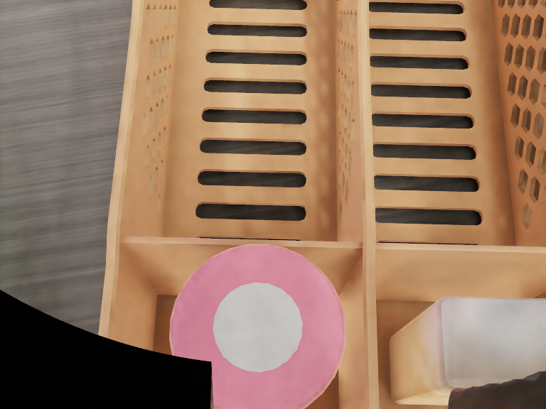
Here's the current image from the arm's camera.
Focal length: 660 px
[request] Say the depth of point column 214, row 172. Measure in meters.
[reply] About 0.31 m.
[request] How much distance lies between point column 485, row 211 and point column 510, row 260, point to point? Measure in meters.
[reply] About 0.08 m.
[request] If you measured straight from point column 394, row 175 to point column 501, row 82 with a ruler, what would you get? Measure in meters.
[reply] About 0.07 m.
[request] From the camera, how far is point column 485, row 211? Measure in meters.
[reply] About 0.30 m.
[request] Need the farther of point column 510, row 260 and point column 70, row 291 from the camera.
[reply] Point column 70, row 291.
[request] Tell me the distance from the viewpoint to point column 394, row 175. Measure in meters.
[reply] About 0.31 m.
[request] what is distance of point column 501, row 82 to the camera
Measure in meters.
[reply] About 0.32 m.
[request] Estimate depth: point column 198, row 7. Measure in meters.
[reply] About 0.33 m.
